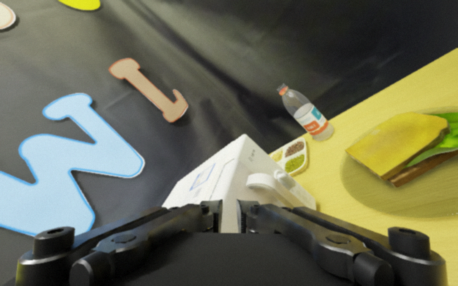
How far must I translate sideways so my jaws align with pixel 427,159?
right: 12.9 inches
Figure out whether pixel 198,172 lies left or right of the hand.
left
What's the along-axis gap between the gripper tips and pixel 427,159?
5.2 inches
